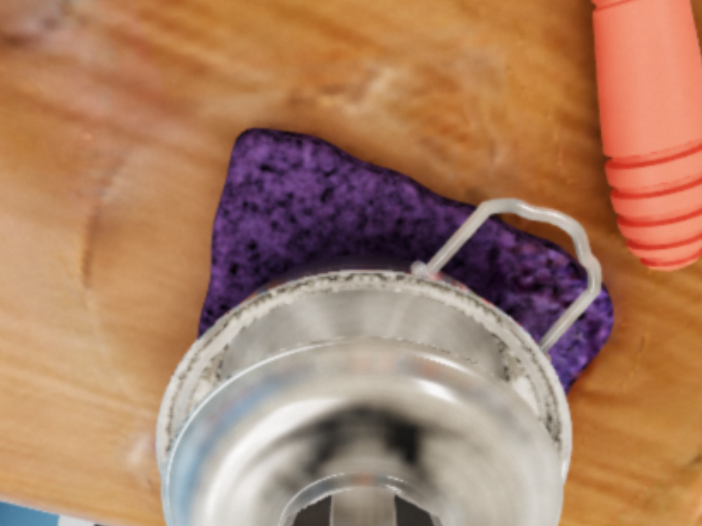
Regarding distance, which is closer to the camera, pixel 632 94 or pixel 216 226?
pixel 632 94

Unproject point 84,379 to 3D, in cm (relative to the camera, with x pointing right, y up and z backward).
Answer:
(-8.0, -3.6, -17.2)

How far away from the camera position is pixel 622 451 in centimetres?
18.1

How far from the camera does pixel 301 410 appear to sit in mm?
116

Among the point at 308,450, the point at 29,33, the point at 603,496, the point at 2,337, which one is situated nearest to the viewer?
the point at 308,450

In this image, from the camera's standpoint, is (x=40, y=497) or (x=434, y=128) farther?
(x=40, y=497)

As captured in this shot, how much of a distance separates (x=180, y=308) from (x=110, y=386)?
0.036 meters

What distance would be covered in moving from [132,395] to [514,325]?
11.7cm

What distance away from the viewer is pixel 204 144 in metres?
0.149

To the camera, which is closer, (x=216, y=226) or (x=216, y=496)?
(x=216, y=496)

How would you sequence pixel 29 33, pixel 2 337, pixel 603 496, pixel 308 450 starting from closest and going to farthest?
pixel 308 450, pixel 29 33, pixel 2 337, pixel 603 496

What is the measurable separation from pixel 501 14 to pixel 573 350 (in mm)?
92

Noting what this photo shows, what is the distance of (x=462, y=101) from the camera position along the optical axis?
145 mm

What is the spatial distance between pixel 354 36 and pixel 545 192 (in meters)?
0.063

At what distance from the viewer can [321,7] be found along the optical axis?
13.8 cm

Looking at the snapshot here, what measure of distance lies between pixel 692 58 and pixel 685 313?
7.5 centimetres

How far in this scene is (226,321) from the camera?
0.128 m

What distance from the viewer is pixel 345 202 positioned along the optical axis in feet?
0.485

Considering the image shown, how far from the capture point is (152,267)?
16.0 centimetres

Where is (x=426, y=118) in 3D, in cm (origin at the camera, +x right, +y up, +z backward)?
(1.9, 3.6, -14.6)

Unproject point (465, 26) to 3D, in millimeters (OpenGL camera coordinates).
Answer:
(27, 56, -139)

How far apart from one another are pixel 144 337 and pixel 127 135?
58mm

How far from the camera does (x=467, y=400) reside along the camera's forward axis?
0.117m
